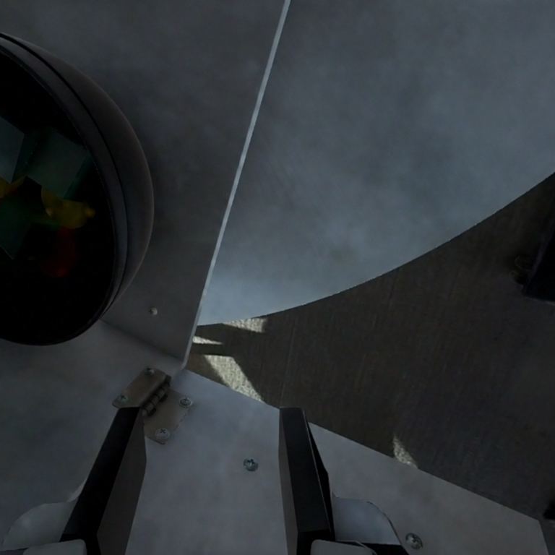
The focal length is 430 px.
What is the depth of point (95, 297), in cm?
27.1
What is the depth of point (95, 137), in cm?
19.0
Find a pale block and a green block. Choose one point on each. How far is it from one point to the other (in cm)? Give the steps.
Pale block: pixel (8, 152), depth ≈ 23.1 cm
Green block: pixel (9, 230), depth ≈ 26.9 cm
Difference in the image plane ≈ 4.2 cm
Depth difference = 26.9 - 23.1 = 3.8 cm
Distance = √(difference in the image plane² + depth difference²) = √(4.2² + 3.8²) = 5.7 cm
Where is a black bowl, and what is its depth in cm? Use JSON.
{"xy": [117, 132], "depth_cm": 20.8}
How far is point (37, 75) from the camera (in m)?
0.178
